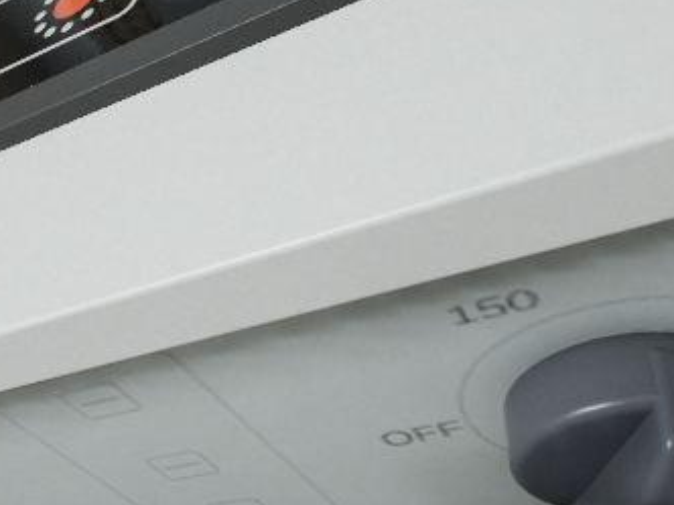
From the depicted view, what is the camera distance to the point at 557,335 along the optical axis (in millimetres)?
134

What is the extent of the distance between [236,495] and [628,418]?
88 mm

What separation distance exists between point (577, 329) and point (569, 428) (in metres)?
0.015

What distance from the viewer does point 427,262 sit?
4.14 inches

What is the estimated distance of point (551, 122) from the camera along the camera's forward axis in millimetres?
97

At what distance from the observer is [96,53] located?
0.144 m

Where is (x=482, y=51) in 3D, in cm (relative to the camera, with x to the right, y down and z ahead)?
(1.7, -2.4, 10.8)

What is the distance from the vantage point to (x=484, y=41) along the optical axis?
10.9 cm

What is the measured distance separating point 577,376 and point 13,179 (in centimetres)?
9.4

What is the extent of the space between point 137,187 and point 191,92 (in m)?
0.018

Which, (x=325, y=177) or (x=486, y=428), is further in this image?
(x=486, y=428)

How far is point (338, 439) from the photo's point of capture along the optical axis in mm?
162

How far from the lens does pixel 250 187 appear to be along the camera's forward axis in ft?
0.369

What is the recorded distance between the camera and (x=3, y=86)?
0.154 metres

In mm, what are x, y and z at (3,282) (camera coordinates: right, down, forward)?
(-49, 4, 125)

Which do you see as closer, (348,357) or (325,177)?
(325,177)

